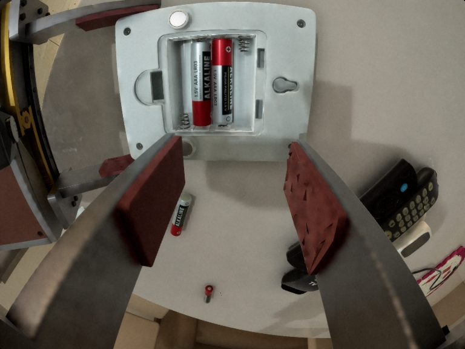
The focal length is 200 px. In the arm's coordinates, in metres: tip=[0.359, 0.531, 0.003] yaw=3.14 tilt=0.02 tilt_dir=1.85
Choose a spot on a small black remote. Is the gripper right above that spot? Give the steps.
Small black remote: at (405, 174)
Going straight down, the gripper lands at: (235, 138)
Error right in the picture ≈ 0.137 m
Error up in the picture ≈ -0.019 m
Picture right, in the arm's axes = (cos(yaw), sin(yaw)) = (cos(3.14), sin(3.14)) = (-1.000, 0.002)
Picture up, in the arm's axes = (-sin(yaw), cos(yaw)) = (-0.002, -1.000)
Move = error right * picture right + error up * picture up = 0.137 * (-1.000, 0.002) + (-0.019) * (-0.002, -1.000) = (-0.137, 0.019) m
New position = tip + move = (0.359, 0.531) + (-0.137, 0.019) = (0.222, 0.550) m
Distance to move = sqrt((-0.137)^2 + 0.019^2) = 0.138 m
Lined up (within 0.02 m)? 0.138 >= 0.02, so no
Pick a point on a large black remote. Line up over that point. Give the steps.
Large black remote: at (409, 209)
Going straight down, the gripper lands at: (235, 138)
Error right in the picture ≈ 0.169 m
Error up in the picture ≈ -0.056 m
Picture right, in the arm's axes = (cos(yaw), sin(yaw)) = (cos(3.14), sin(3.14)) = (-1.000, 0.002)
Picture up, in the arm's axes = (-sin(yaw), cos(yaw)) = (-0.002, -1.000)
Move = error right * picture right + error up * picture up = 0.169 * (-1.000, 0.002) + (-0.056) * (-0.002, -1.000) = (-0.169, 0.056) m
New position = tip + move = (0.359, 0.531) + (-0.169, 0.056) = (0.190, 0.587) m
Distance to move = sqrt((-0.169)^2 + 0.056^2) = 0.178 m
Lined up before the move (within 0.02 m)? 0.178 >= 0.02, so no
